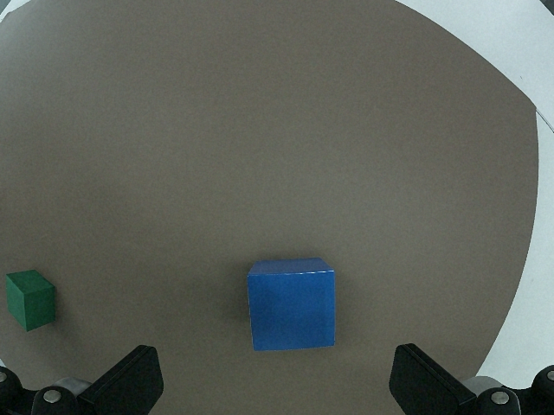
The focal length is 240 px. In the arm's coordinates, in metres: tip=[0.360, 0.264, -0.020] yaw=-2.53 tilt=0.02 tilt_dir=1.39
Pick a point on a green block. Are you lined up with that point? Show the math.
Green block: at (35, 295)
Spot straight below the gripper: (277, 318)
Gap right in the image ≈ -0.252 m
Gap up in the image ≈ -0.026 m (as if seen from straight overhead; perspective puts the point's pixel above the landing spot)
Image right, in the arm's axes = (cos(yaw), sin(yaw)) = (cos(-2.53), sin(-2.53)) = (-0.819, -0.574)
Image up, in the arm's axes = (-sin(yaw), cos(yaw)) = (0.574, -0.819)
Move = gap right * image right + gap up * image up = -0.252 * (-0.819, -0.574) + (-0.026) * (0.574, -0.819) = (0.191, 0.166) m
Target = tip + move = (0.360, 0.264) + (0.191, 0.166) = (0.551, 0.430) m
Length of the move = sqrt(0.191^2 + 0.166^2) = 0.253 m
Lined up (within 0.02 m)? 0.253 >= 0.02, so no
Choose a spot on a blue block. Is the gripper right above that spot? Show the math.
Blue block: at (281, 291)
Spot straight below the gripper: (277, 318)
Gap right in the image ≈ 0.002 m
Gap up in the image ≈ 0.017 m
Image right, in the arm's axes = (cos(yaw), sin(yaw)) = (cos(-2.53), sin(-2.53)) = (-0.819, -0.574)
Image up, in the arm's axes = (-sin(yaw), cos(yaw)) = (0.574, -0.819)
Move = gap right * image right + gap up * image up = 0.002 * (-0.819, -0.574) + 0.017 * (0.574, -0.819) = (0.008, -0.015) m
Target = tip + move = (0.360, 0.264) + (0.008, -0.015) = (0.368, 0.249) m
Length of the move = sqrt(0.008^2 + (-0.015)^2) = 0.017 m
Lined up (within 0.02 m)? 0.017 < 0.02, so yes
